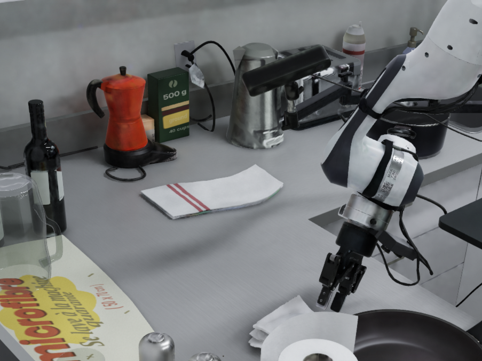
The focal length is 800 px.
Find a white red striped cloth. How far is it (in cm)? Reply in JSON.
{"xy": [238, 187], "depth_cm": 201.4}
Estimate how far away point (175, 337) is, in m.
1.49
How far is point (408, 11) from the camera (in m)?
2.85
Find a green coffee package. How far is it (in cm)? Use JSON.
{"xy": [174, 118], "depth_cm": 222.4}
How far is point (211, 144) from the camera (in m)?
2.25
